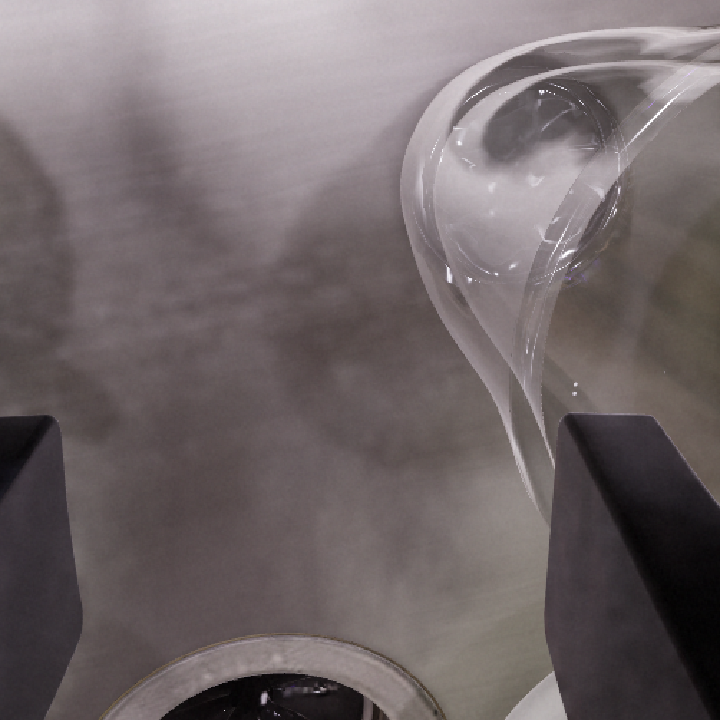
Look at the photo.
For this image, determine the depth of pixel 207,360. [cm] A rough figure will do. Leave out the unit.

23

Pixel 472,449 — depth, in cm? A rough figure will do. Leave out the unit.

26

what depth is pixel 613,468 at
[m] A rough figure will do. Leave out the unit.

0.06

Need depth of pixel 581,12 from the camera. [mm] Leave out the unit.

216

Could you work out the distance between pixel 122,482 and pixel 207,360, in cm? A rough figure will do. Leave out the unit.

4

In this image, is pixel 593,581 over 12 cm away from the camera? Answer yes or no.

No.

